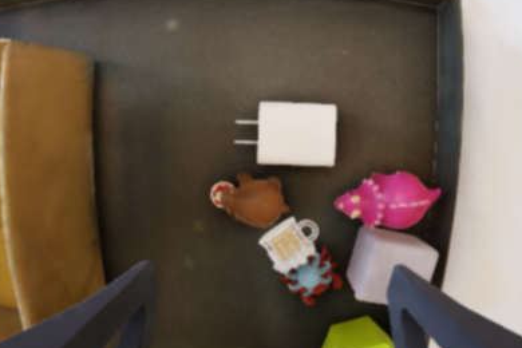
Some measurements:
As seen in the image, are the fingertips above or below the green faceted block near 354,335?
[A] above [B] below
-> A
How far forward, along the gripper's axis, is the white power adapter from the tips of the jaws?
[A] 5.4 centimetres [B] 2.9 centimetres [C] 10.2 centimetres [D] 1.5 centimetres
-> C
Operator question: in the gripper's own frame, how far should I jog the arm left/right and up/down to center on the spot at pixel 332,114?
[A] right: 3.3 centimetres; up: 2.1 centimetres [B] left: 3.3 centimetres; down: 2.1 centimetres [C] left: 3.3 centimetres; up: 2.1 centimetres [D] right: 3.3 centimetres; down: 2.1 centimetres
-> A
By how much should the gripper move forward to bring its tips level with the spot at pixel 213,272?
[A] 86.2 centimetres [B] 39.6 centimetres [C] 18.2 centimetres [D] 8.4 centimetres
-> D
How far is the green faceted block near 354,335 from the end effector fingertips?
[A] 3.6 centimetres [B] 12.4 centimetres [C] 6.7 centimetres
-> B
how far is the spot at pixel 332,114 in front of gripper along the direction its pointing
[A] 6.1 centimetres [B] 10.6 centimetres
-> B
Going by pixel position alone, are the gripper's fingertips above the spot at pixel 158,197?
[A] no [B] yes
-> A
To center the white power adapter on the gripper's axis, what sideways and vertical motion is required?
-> Right: 0.1 centimetres; up: 1.2 centimetres
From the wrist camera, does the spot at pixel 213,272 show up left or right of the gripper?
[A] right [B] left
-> B
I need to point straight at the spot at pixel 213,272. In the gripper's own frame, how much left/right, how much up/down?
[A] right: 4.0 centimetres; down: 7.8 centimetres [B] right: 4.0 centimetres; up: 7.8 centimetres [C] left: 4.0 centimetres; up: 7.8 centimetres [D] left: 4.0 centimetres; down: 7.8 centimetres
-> D
